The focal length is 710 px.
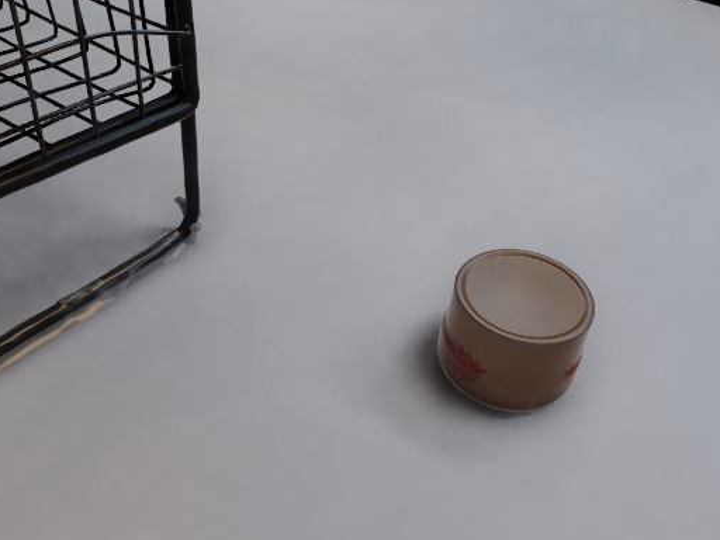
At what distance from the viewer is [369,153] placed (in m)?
0.24

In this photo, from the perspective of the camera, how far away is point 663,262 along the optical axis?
206 mm

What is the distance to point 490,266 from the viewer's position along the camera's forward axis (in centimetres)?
16.4

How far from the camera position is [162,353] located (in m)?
0.17

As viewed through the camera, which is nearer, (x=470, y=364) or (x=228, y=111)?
(x=470, y=364)

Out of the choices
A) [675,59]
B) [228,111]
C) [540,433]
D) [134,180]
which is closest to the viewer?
[540,433]

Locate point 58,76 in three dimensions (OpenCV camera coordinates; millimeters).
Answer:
(-111, -71, 264)

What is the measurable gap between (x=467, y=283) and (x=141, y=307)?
0.08m

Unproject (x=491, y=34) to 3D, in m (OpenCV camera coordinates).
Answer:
(0.060, -0.107, 0.324)

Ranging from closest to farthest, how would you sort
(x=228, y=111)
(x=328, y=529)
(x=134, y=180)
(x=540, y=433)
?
(x=328, y=529) < (x=540, y=433) < (x=134, y=180) < (x=228, y=111)

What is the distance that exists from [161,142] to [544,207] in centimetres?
12.6

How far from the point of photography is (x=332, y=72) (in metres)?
0.28

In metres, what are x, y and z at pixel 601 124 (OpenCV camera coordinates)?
(0.091, -0.055, 0.267)

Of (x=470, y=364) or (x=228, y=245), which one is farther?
(x=228, y=245)

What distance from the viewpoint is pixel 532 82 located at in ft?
0.95

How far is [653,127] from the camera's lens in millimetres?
268

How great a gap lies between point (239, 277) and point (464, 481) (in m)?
0.08

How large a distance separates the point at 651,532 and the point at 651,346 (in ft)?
0.18

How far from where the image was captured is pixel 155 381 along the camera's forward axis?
16.0 centimetres

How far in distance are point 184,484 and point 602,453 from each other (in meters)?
0.09

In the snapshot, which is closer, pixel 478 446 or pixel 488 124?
pixel 478 446

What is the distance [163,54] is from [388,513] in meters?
0.21

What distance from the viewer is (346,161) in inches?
9.24
